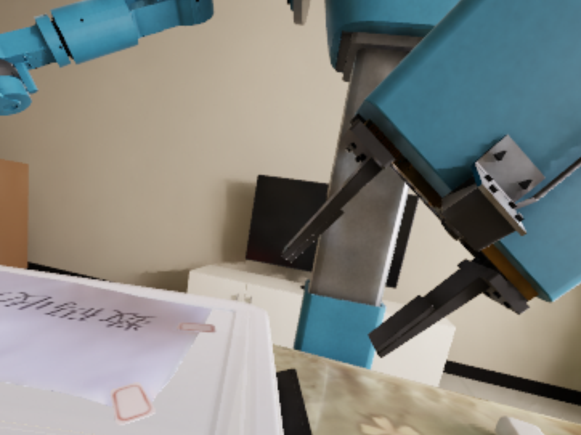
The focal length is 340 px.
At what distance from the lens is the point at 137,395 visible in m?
0.122

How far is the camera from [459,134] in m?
0.179

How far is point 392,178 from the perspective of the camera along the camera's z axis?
58.6 centimetres

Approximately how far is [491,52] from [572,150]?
5.7 cm

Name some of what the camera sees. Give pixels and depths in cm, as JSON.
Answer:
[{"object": "white charger", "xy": [524, 434], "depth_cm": 36.1}, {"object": "clear plastic lid", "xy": [191, 398], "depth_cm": 13.5}]

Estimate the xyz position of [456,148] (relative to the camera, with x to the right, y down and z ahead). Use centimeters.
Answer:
(7.5, -2.8, 17.9)

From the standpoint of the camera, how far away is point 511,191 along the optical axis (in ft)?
0.582

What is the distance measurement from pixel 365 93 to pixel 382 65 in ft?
0.149

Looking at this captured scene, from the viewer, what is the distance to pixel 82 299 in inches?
8.90

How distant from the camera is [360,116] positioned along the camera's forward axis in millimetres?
209

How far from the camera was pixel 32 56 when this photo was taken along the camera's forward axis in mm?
595

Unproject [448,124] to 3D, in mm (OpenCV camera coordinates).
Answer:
(70, -38, 178)

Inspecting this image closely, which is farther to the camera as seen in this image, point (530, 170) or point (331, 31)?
point (331, 31)

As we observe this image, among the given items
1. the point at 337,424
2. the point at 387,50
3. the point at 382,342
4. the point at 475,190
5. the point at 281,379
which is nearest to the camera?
the point at 475,190

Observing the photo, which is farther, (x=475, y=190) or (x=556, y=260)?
(x=556, y=260)

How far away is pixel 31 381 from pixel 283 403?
5.99 inches

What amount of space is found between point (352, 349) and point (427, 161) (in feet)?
1.560

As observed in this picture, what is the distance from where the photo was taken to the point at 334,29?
60.0cm
